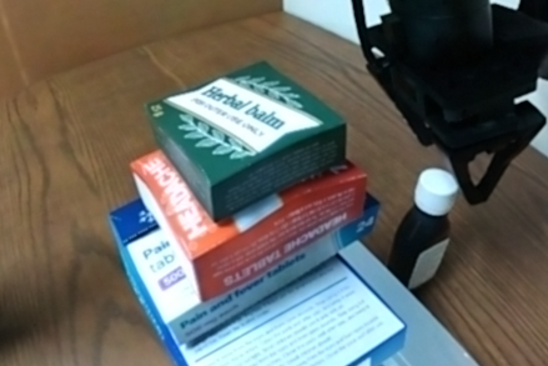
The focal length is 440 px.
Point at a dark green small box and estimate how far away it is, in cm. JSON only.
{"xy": [235, 131], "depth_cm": 15.9}
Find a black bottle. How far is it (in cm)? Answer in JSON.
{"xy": [420, 232], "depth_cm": 30.8}
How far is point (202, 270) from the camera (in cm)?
17.1
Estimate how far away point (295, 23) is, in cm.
83.5
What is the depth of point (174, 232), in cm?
16.9
